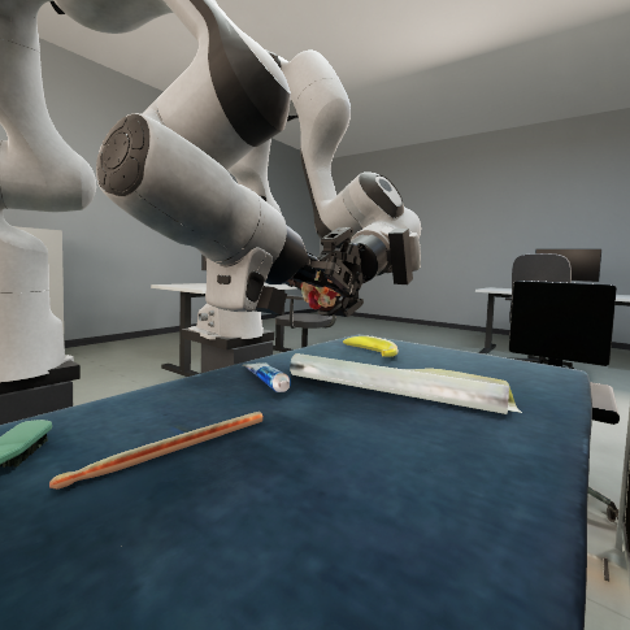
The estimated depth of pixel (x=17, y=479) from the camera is 0.372 meters.
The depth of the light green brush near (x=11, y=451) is 0.383 meters.
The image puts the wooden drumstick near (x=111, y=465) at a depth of 0.384 meters.
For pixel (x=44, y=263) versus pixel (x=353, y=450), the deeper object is pixel (x=44, y=263).
